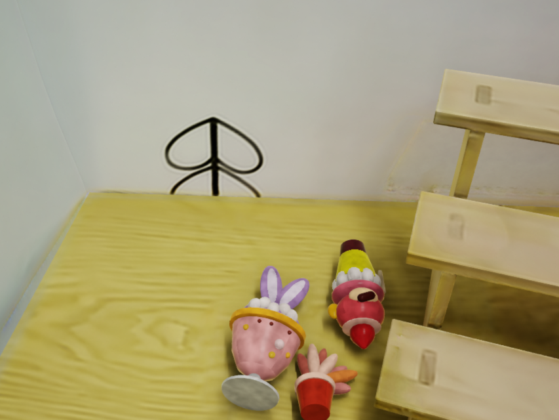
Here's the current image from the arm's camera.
Let me know the depth of the spot at (430,319). Answer in inches. Roughly is fine. Say it as you would aloud.
Answer: fifteen inches
Is the camera more than 30 inches away from the pink cup at (254,354)? Yes or no?
Answer: no
how far the pink cup at (254,354) from the spot at (542,113)
Answer in inches. Roughly is fine. Say it as you would aloud.
Answer: nine inches
